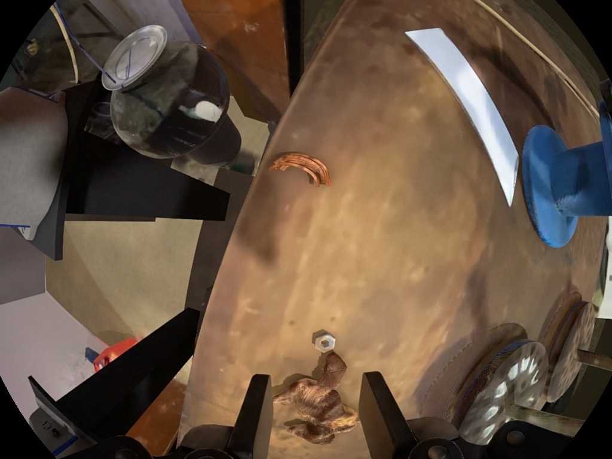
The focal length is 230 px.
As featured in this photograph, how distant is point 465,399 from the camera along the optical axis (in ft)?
0.414

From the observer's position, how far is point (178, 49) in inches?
16.94

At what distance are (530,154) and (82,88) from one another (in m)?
0.473

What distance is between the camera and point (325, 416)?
0.449 ft

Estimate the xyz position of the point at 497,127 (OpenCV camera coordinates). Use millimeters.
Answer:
(177, -94, 150)

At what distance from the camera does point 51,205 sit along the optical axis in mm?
142

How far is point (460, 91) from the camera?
149 millimetres

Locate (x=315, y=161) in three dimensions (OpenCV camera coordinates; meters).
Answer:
(0.006, -0.044, 0.145)

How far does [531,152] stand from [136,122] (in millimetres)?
759

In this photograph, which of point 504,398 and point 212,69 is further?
point 212,69

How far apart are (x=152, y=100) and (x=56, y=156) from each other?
412mm

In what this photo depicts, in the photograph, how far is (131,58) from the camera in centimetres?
37.4

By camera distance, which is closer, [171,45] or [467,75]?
[467,75]

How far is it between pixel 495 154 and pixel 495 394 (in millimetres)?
211

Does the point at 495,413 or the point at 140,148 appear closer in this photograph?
the point at 495,413

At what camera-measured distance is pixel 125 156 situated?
295 millimetres

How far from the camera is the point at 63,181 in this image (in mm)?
143

